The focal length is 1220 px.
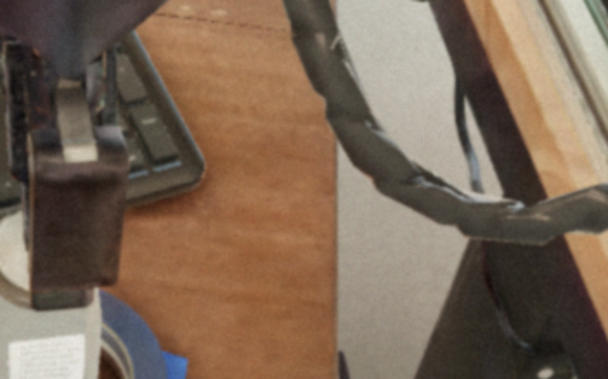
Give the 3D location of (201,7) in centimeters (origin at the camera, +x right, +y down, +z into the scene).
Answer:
(-6.2, -11.1, 73.9)

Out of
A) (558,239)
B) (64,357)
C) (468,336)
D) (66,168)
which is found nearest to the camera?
(66,168)

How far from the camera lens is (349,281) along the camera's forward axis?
5.222 feet

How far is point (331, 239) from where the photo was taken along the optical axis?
63.5cm

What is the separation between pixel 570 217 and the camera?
0.298m

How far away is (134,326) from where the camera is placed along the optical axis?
551 mm

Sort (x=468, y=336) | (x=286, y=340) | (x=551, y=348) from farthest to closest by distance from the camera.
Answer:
(x=468, y=336) > (x=551, y=348) > (x=286, y=340)

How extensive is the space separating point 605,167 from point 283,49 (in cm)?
20.2

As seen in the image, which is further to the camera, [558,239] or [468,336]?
[468,336]

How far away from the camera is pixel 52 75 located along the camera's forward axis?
1.159 feet

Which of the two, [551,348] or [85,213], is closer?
[85,213]

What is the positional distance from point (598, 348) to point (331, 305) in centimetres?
14.6

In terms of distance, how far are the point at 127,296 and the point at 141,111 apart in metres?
0.109

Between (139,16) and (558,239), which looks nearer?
(139,16)

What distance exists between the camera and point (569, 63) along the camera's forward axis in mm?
693

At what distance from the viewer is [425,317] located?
1572 millimetres

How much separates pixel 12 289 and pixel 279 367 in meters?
0.163

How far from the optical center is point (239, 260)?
0.616 metres

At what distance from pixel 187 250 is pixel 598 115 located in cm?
22.6

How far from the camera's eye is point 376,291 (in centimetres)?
158.7

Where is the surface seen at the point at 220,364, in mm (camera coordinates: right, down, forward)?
(-39, 82, 574)

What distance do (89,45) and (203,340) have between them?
10.16 inches

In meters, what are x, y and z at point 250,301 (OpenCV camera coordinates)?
(-0.026, 0.055, 0.600)
